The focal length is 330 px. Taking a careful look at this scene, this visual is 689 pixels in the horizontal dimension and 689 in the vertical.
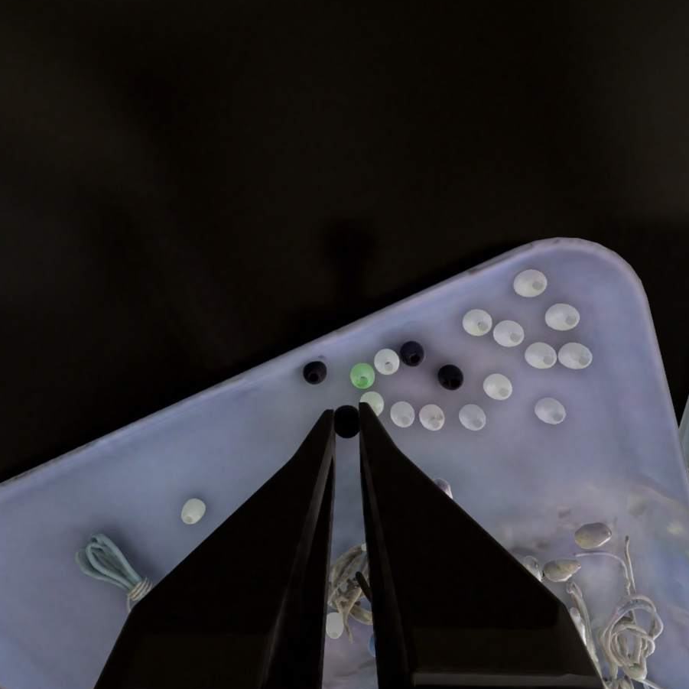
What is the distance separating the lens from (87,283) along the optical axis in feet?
0.449

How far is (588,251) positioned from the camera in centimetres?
11.5

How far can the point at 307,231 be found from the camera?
0.130m

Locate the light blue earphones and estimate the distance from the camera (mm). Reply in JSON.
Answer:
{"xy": [92, 569], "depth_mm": 167}

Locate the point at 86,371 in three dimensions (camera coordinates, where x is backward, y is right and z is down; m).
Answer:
(-0.148, -0.120, 0.012)

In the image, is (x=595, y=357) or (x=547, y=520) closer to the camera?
(x=595, y=357)

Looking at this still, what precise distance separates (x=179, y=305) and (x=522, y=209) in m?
0.144

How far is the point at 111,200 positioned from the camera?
0.128 metres

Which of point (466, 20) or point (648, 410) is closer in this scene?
point (466, 20)

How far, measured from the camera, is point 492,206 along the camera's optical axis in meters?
0.127

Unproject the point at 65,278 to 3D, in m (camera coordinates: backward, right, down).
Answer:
(-0.136, -0.120, -0.028)

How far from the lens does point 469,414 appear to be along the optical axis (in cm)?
14.0

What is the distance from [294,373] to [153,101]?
0.116 meters

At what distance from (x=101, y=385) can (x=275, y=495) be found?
133 millimetres

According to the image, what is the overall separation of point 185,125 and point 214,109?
0.041 feet

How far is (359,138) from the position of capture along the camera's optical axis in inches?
4.76

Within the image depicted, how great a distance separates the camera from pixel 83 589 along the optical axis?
183mm
